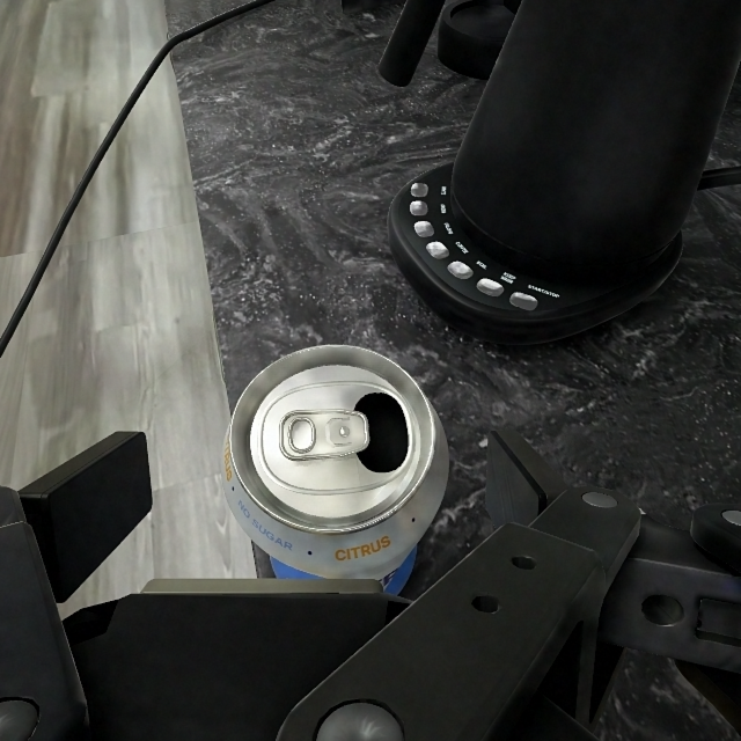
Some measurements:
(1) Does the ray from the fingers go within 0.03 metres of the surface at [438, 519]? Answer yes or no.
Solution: No
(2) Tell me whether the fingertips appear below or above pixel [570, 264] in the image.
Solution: Below
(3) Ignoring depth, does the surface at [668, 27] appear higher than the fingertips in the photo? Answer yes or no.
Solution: Yes
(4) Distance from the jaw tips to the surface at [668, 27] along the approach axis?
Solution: Around 0.083 metres
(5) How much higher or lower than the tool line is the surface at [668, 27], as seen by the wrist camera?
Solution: 0.146 metres up
